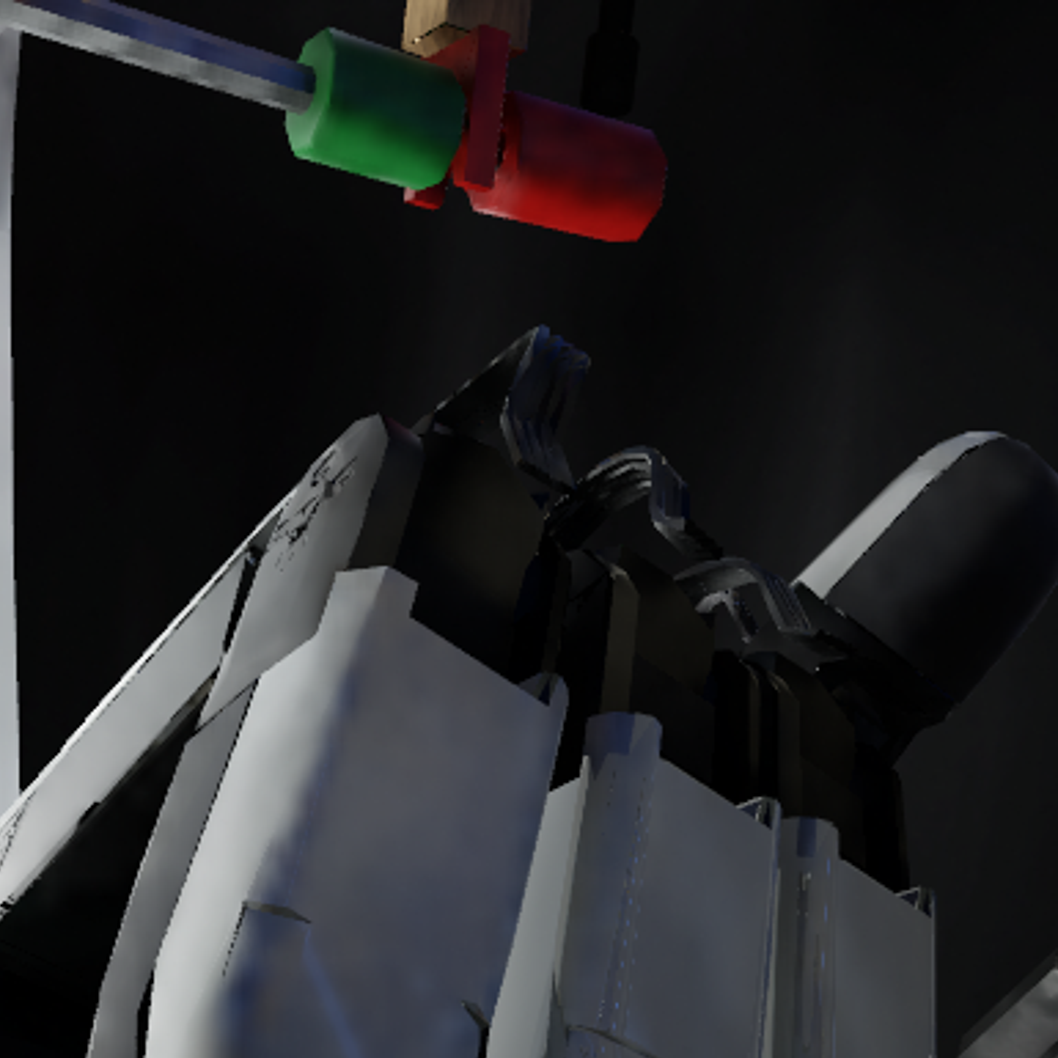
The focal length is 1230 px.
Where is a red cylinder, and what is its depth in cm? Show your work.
Location: (611, 179)
Edges: (554, 227), (587, 112)
Size in the image = √((587 - 554)² + (227 - 112)²) = 120 px
True size ≈ 2.1 cm
Distance from the camera = focal length × true size / size in the image = 1230 × 2.1 / 120 = 21.5 cm
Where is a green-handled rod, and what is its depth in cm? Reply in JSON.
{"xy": [353, 83], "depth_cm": 19.1}
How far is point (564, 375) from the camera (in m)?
0.08
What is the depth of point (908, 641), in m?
0.13
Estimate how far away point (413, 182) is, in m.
0.21
